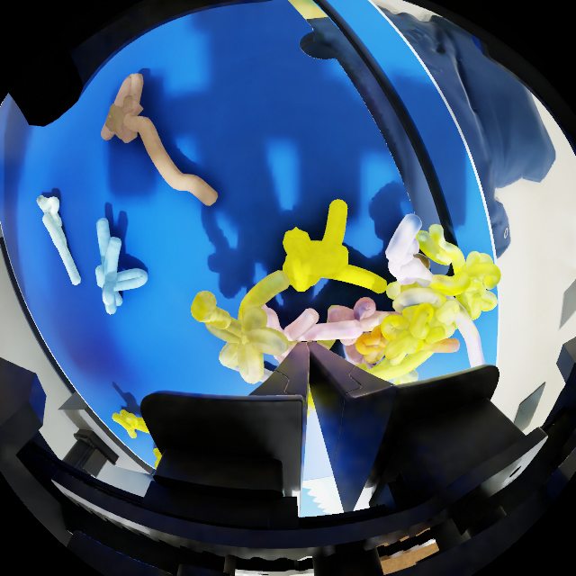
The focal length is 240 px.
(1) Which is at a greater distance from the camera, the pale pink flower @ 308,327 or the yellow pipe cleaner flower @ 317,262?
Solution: The pale pink flower.
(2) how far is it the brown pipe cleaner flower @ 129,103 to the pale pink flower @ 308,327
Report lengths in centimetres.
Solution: Around 14.0 cm.
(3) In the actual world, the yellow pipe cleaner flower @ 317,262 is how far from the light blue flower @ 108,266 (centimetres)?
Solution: Around 10.6 cm.
